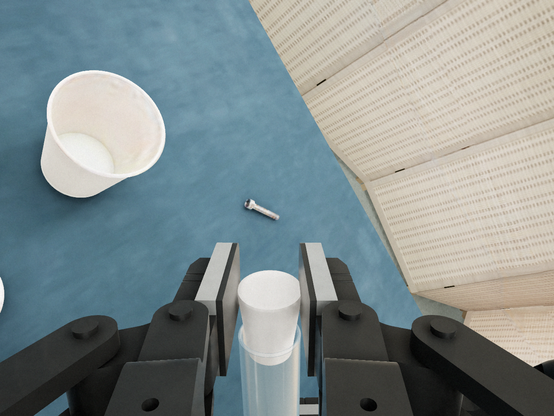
1. Which is farther out, the silver screw at <249, 203> or the white paper cup at <91, 131>?
the silver screw
2. Can you tell if the spot at <345, 349> is closer to the camera than the spot at <252, 291>?
yes
3. Along the viewing direction, how far away is the spot at <295, 163>?
49.1 cm
4. Compute the depth of the spot at <241, 181> in camera coordinates.
43.2 cm
5. Is the spot at <460, 357> nearer the camera than the spot at <25, 232>, or is it the reverse?
the spot at <460, 357>
6. If I'm looking through this camera, how far away is the spot at <119, 179>?
27.9 cm
7. distance from the white paper cup at <91, 131> to the silver screw at <249, 203>?
16.2 cm
